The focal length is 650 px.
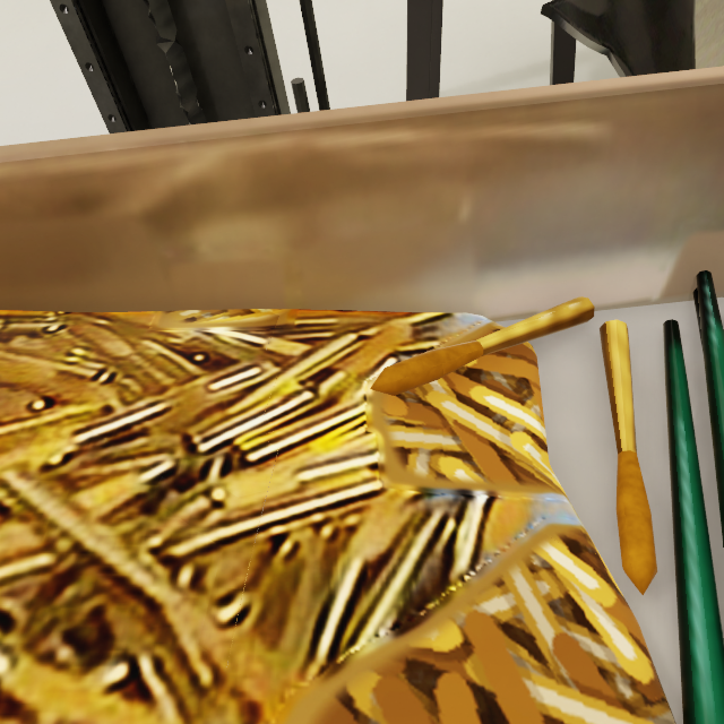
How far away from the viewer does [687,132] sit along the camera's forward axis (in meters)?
0.138

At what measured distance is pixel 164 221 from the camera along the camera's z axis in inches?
5.60

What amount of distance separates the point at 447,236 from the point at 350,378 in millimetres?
40

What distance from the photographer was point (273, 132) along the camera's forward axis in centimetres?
13.3

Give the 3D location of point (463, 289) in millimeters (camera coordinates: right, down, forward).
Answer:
(25, -18, 161)

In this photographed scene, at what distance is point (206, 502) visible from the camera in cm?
10.8

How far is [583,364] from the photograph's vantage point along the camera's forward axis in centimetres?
15.8

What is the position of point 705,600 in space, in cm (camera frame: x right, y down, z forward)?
(5.9, 4.1, 11.3)

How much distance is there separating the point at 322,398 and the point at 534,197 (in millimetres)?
65

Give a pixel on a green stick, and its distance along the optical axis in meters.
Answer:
(705, 691), 0.103 meters

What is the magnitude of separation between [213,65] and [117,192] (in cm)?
42.3

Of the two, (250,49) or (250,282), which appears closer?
(250,282)

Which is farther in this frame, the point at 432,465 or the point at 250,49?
the point at 250,49

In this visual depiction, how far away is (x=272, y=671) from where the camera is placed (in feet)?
0.298

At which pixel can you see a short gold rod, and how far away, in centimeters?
(634, 527), 12.4 centimeters

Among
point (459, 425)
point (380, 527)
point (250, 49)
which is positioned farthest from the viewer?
point (250, 49)

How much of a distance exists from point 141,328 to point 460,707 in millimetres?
104

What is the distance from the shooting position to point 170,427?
121mm

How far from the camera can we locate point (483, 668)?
0.327ft
